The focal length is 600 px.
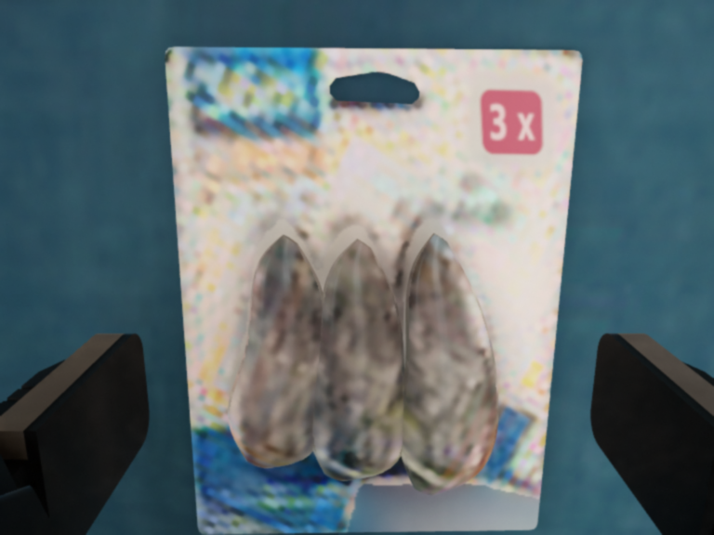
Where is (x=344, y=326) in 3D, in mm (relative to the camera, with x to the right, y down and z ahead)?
(-4, 18, 186)

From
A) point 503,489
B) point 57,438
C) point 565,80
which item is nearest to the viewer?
point 57,438

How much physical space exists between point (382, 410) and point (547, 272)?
0.070 meters

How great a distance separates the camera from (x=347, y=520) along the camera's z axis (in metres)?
0.220

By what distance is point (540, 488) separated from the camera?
8.58 inches

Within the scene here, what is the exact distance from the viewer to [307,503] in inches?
8.60

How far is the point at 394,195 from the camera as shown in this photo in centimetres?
19.0

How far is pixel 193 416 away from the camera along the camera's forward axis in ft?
0.685

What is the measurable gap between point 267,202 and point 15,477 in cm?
12.6

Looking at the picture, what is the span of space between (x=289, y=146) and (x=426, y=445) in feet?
0.348

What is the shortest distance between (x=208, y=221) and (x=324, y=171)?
0.041 meters

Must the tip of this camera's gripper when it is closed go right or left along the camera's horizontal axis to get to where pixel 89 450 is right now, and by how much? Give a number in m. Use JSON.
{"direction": "left", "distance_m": 0.043}

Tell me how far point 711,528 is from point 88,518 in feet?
0.287

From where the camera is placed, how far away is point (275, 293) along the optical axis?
18.4cm

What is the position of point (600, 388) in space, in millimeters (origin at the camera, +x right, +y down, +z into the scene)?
(45, 23, 111)

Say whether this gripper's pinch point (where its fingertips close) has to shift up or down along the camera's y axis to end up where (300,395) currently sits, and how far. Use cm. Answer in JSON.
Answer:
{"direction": "down", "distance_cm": 2.1}

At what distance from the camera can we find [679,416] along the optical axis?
3.30 inches

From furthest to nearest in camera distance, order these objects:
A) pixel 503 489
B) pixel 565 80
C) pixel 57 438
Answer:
1. pixel 503 489
2. pixel 565 80
3. pixel 57 438

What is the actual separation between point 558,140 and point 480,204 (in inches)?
1.21

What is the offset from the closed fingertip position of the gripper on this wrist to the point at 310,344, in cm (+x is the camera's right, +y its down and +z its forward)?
(-1.7, 0.4, 7.0)

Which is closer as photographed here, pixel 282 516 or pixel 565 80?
pixel 565 80

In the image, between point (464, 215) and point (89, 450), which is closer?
point (89, 450)

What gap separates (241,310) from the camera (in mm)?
199

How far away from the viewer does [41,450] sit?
0.076 metres

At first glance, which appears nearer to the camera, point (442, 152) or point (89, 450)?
point (89, 450)

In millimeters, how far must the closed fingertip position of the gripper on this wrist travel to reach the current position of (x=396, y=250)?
80

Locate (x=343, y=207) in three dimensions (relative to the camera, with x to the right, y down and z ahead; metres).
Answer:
(-0.004, -0.019, 0.191)
